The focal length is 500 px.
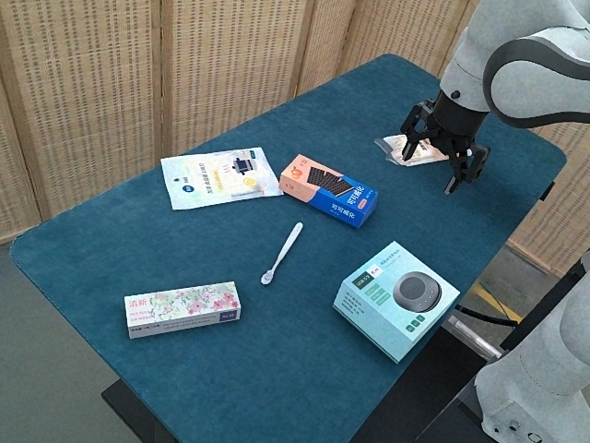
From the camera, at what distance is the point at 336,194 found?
116.7cm

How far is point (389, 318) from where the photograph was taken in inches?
35.69

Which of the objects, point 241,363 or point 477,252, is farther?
point 477,252

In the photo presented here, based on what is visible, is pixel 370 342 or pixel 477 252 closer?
pixel 370 342

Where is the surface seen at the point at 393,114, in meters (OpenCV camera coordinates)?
(0.300, -0.326, 1.531)

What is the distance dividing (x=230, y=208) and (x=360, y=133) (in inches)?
19.41

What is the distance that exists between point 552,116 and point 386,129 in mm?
941

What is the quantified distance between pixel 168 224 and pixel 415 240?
1.849 ft

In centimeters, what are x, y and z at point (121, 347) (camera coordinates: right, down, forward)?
(-29.9, 21.7, 87.9)

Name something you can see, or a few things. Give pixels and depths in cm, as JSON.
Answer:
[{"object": "white packet", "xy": [212, 175], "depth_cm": 118.7}, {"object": "speakerphone box", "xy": [381, 288], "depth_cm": 95.1}, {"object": "white toothbrush", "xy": [265, 281], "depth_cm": 101.8}, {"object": "floral toothpaste box", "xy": [219, 306], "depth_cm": 92.8}]

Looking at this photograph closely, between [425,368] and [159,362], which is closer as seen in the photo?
[159,362]

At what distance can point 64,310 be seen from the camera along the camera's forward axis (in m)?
0.907

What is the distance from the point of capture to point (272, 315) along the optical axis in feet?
3.198

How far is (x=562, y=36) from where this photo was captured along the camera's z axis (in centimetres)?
55.8

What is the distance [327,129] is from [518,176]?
1.859 ft

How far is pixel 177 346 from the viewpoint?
897mm

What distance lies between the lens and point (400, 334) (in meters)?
0.898

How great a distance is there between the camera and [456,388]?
1.568 m
